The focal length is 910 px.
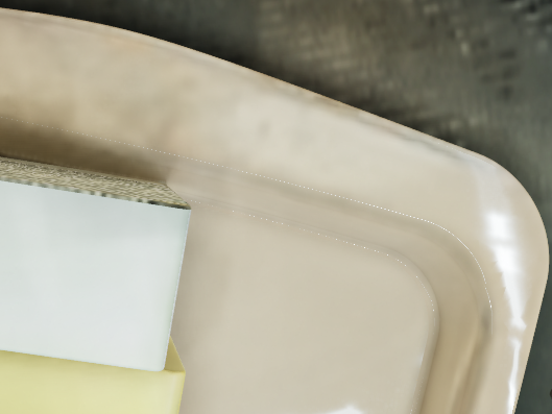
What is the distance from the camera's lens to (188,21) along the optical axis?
146 millimetres

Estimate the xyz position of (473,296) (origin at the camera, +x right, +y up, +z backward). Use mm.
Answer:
(31, -14, -150)

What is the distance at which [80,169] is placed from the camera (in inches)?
5.59

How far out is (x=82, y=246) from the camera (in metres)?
0.109

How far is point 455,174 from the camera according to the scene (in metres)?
0.146

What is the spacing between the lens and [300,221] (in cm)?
15.0

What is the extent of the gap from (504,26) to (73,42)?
0.071 metres

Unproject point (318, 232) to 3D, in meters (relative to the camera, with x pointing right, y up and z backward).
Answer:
(0.007, -0.004, -0.152)

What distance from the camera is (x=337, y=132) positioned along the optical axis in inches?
5.56

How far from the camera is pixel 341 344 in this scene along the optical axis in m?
0.155

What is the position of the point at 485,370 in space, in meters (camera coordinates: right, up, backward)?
(0.032, -0.026, -0.150)

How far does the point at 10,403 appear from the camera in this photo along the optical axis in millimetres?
115

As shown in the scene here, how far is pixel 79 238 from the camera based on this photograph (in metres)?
0.109
